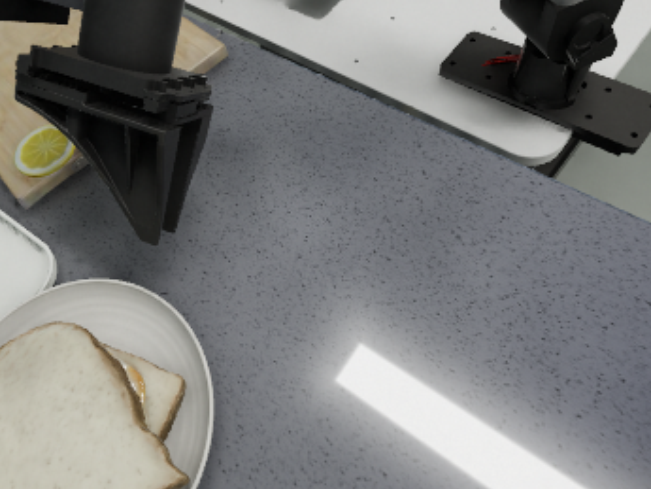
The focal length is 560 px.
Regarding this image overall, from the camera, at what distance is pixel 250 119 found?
0.494m

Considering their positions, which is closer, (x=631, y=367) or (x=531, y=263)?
(x=631, y=367)

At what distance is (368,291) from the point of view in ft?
1.358

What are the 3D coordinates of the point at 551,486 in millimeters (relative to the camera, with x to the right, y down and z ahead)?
(122, 133, 357)

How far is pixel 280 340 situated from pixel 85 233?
0.191m

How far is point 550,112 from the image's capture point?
0.587m

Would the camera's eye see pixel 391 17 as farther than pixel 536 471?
Yes

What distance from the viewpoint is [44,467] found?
1.050 feet

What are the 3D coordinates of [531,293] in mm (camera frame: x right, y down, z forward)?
(132, 30, 409)

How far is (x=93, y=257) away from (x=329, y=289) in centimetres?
19.3

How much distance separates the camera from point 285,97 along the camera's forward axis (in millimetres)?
503

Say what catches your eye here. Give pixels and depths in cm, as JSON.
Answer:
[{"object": "bread slice", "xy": [59, 476], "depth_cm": 31.9}, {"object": "yellow lemon slice", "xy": [38, 150], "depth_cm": 46.4}]

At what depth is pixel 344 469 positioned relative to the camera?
36.2 centimetres

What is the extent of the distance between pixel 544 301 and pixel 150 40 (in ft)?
0.988

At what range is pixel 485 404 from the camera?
0.377 meters

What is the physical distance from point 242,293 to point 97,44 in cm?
20.7

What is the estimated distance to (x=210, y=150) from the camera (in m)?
0.481

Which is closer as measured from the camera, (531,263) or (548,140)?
(531,263)
